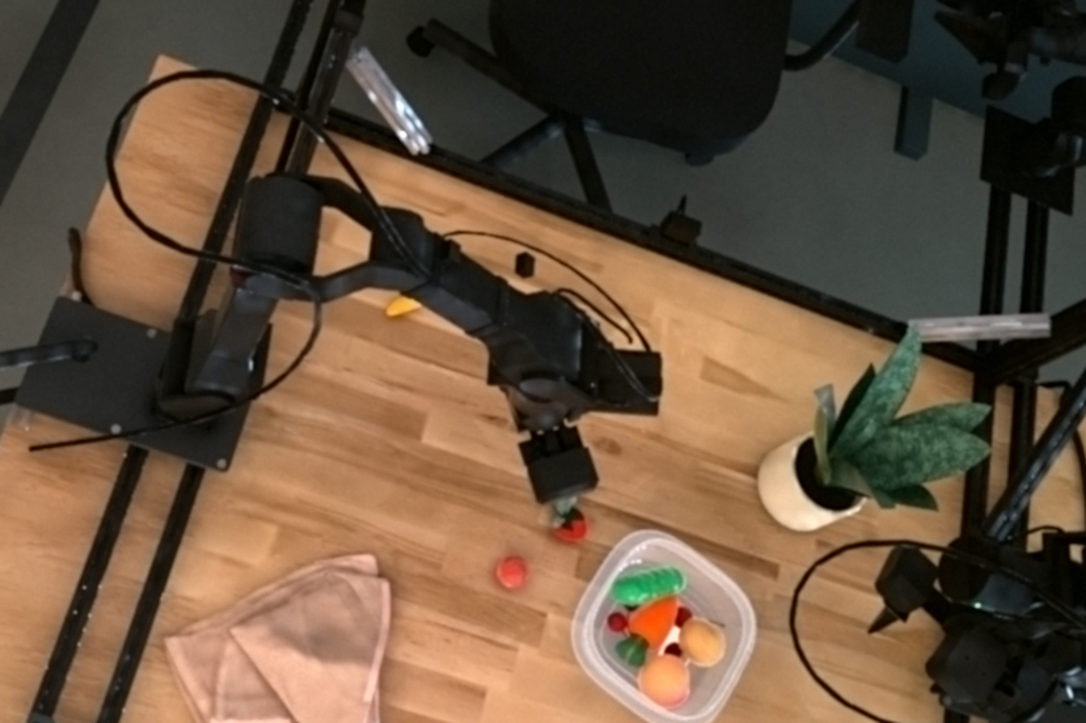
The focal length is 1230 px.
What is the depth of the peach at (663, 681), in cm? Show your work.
Physical size ≈ 5.0 cm
Edge pixels: (637, 681), (689, 681)
Size in pixels = 689 − 637 = 52 px
Depth = focal length × physical size / size in pixels = 1230 × 5.0 / 52 = 118.3 cm
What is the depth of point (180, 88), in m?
1.342
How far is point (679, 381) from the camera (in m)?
1.395
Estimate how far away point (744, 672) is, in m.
1.304
